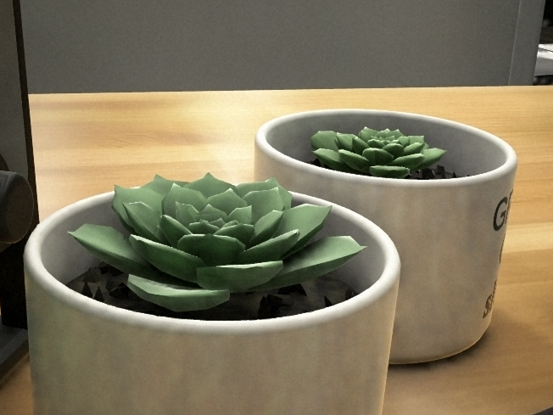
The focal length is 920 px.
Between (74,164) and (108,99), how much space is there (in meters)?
0.126

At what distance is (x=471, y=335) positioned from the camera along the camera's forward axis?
270mm

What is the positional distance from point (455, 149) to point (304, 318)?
0.155 metres

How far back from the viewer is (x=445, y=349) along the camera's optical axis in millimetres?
264

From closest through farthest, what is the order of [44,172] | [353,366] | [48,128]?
[353,366], [44,172], [48,128]

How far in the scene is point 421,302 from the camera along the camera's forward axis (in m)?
0.255

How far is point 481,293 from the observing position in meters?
0.266

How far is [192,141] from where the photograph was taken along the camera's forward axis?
469 millimetres

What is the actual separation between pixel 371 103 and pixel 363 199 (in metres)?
0.333

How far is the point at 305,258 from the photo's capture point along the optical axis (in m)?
0.191

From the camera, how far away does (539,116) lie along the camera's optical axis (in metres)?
0.562

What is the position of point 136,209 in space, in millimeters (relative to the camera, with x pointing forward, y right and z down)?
(192, -29, 0)

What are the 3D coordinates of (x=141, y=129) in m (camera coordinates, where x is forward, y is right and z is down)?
(0.485, -0.071, -0.041)

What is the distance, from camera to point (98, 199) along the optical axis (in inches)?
8.52

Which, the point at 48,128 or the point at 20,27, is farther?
the point at 48,128

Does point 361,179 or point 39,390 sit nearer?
point 39,390

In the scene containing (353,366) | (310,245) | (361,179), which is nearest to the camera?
(353,366)

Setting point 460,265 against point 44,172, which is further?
point 44,172

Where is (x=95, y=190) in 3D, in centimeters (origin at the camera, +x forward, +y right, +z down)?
(39.1, -7.7, -0.7)

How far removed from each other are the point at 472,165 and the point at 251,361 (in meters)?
0.158

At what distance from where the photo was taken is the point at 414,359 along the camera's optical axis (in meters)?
0.262

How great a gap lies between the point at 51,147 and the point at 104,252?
28.1cm

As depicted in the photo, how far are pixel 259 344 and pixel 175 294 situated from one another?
0.69 inches
